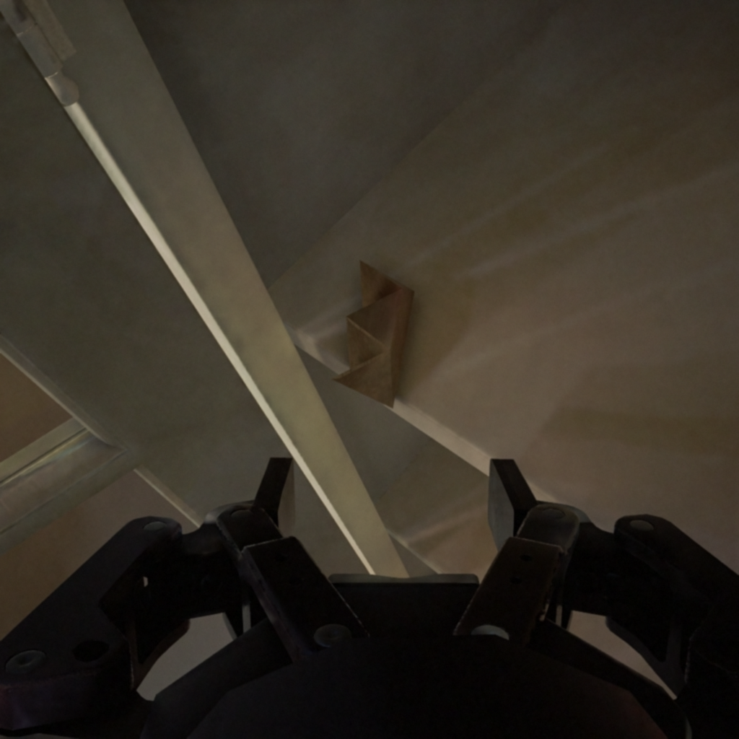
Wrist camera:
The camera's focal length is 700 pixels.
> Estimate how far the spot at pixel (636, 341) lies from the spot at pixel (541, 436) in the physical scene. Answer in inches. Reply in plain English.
Measured point to point, the spot at pixel (541, 436) and the spot at pixel (636, 341) are 2.3 inches apart.
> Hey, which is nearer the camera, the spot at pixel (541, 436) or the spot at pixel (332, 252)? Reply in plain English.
Between the spot at pixel (541, 436) and the spot at pixel (332, 252), the one closer to the camera is the spot at pixel (541, 436).
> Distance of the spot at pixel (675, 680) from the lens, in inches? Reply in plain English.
Measured from the camera, the spot at pixel (675, 680) is 5.5 inches away.
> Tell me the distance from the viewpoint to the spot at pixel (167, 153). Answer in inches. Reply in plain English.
The photo places the spot at pixel (167, 153) at a depth of 9.3 inches.
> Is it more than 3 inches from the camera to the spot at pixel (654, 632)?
Yep.
